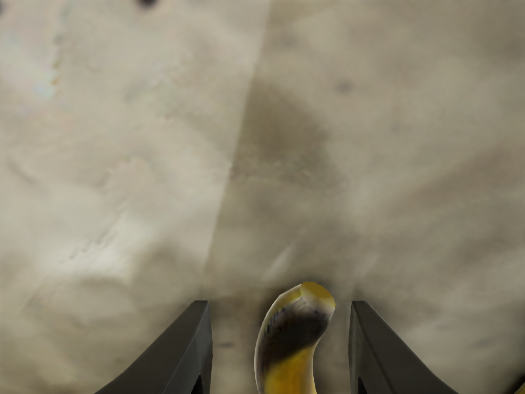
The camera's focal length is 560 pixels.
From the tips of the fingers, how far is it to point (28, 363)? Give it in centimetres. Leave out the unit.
6.3

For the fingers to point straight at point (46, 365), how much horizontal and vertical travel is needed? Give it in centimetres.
left by 5.5 and down by 2.0

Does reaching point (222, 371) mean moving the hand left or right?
left

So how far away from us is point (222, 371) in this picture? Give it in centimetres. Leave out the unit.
13.3

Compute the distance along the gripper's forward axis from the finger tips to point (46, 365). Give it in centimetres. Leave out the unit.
0.6

